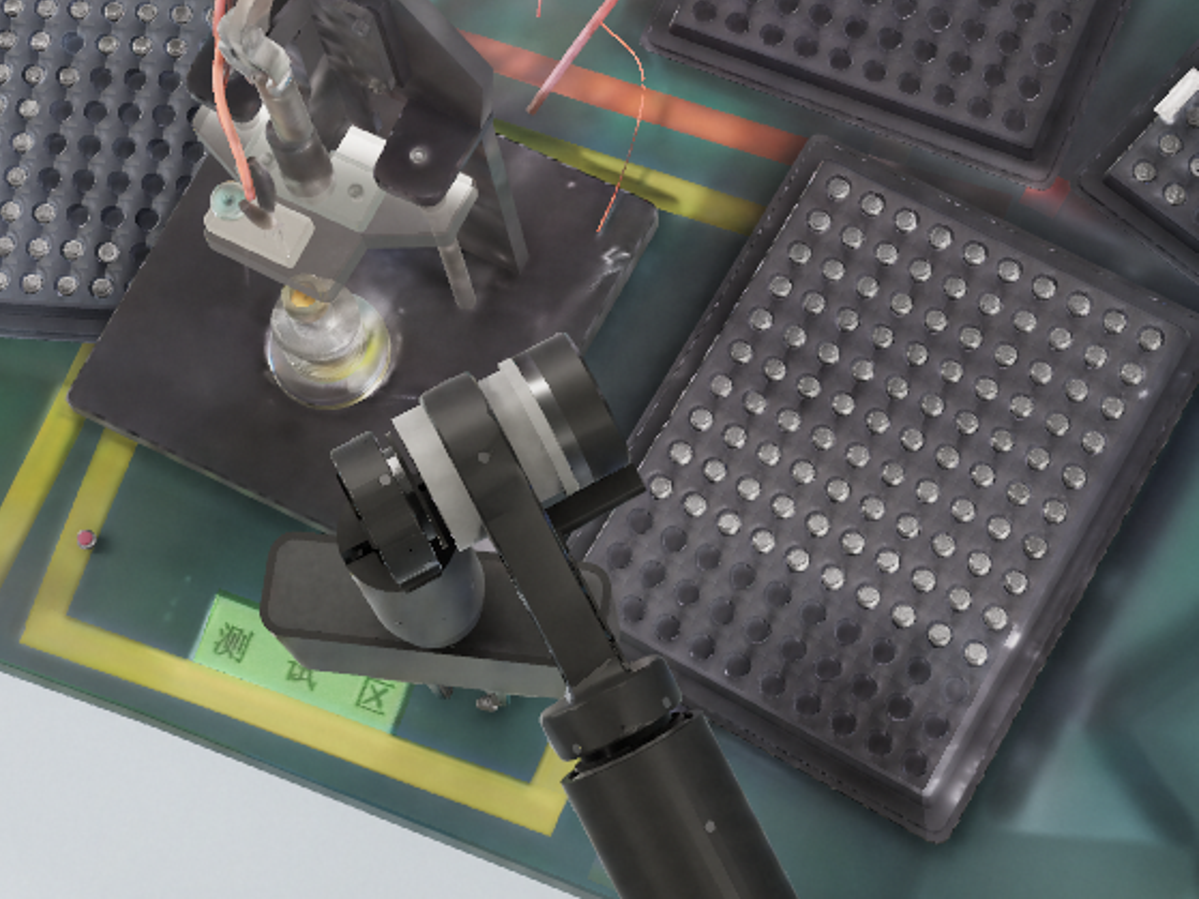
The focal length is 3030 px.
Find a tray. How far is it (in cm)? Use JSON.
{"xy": [811, 509], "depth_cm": 141.5}
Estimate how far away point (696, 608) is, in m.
1.406
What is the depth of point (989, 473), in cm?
140.9
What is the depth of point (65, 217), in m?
1.541
